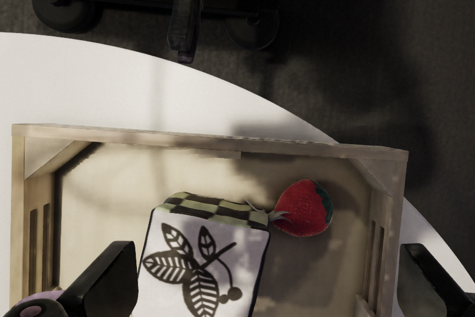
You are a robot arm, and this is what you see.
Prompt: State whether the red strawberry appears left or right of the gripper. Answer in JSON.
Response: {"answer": "right"}

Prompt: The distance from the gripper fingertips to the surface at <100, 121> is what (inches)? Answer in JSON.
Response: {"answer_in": 9.5}

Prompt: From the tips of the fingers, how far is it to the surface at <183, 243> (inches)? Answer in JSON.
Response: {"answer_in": 5.3}

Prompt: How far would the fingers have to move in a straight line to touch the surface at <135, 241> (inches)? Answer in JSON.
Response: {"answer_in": 8.9}

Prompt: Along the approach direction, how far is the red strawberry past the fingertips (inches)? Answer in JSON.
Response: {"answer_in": 6.2}

